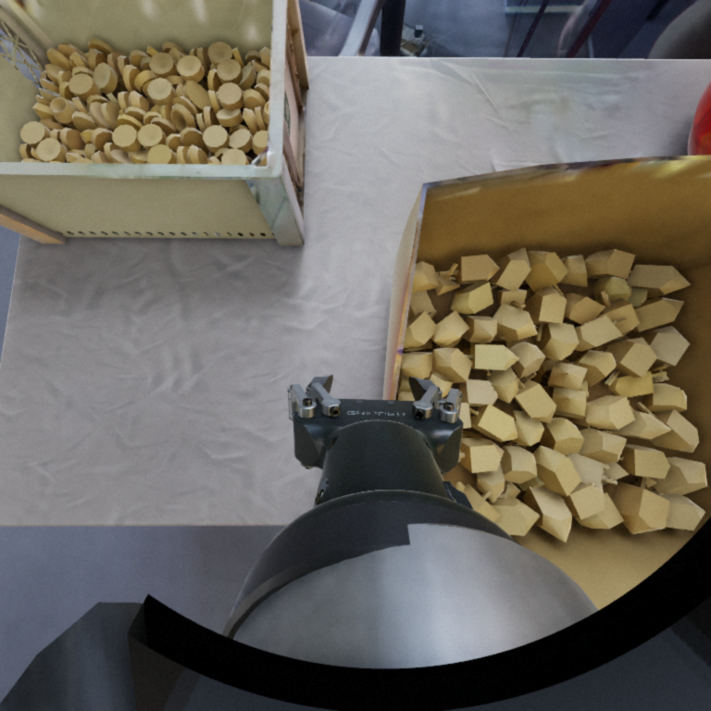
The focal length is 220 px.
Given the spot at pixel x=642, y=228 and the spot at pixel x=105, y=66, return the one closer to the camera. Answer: spot at pixel x=642, y=228
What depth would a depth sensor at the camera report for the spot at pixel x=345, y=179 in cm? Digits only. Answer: 38.9
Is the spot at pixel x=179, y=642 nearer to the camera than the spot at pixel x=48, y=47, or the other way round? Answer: spot at pixel x=179, y=642
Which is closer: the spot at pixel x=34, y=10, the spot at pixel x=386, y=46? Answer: spot at pixel x=34, y=10
